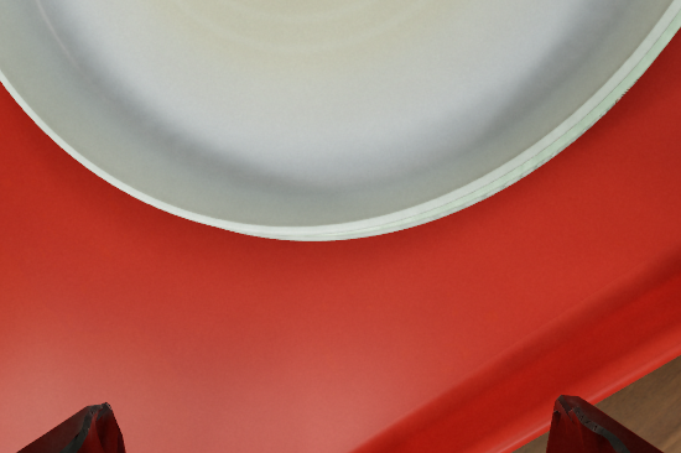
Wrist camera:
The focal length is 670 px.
Your fingertips get to pixel (291, 430) if you move the hand 1.3 centimeters to the left, 7.0 centimeters down and 7.1 centimeters forward.
The gripper is lined up with pixel (474, 448) once it moves 3.4 centimeters to the right and 5.1 centimeters down.
The distance separating pixel (421, 271) from the fingertips is 8.5 centimeters.
Along where the gripper points, the separation between its tips and pixel (474, 448) is 4.6 centimeters.
